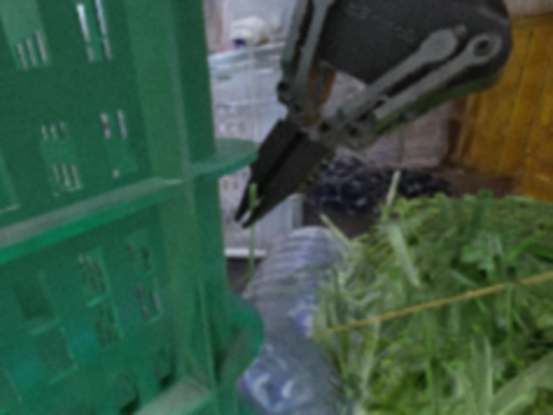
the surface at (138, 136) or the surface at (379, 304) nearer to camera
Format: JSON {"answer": "surface at (138, 136)"}
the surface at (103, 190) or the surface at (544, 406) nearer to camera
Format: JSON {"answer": "surface at (103, 190)"}
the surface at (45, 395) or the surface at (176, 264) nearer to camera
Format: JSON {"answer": "surface at (45, 395)"}
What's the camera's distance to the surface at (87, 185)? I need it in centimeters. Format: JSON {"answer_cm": 8.6}
